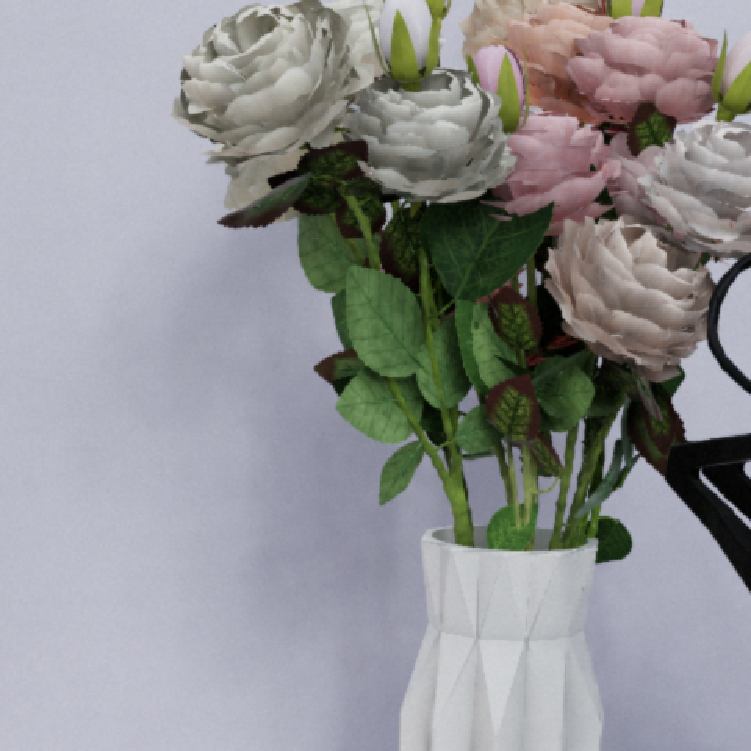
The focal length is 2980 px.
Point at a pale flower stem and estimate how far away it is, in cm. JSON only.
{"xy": [642, 282], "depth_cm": 110.9}
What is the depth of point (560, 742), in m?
1.169
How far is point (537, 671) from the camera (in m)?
1.170
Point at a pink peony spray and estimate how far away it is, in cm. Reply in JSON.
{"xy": [513, 318], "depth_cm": 113.9}
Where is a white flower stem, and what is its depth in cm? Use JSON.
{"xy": [402, 146], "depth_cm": 109.7}
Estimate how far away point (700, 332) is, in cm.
113.7
